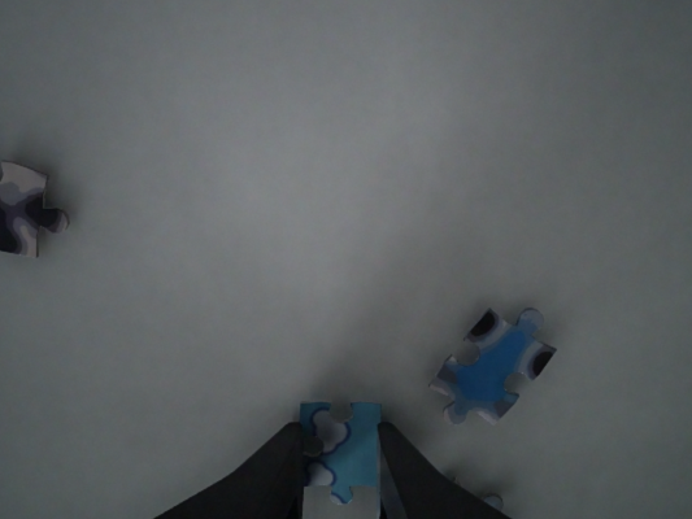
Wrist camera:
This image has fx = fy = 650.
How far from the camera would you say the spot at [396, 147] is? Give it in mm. Around 111 mm
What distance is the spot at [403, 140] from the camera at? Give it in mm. Around 110 mm
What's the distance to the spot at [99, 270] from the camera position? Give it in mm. Around 118 mm
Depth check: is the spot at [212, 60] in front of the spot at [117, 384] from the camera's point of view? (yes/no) Yes
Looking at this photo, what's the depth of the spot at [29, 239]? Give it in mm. Around 114 mm
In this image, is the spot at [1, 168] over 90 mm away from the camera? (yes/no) Yes
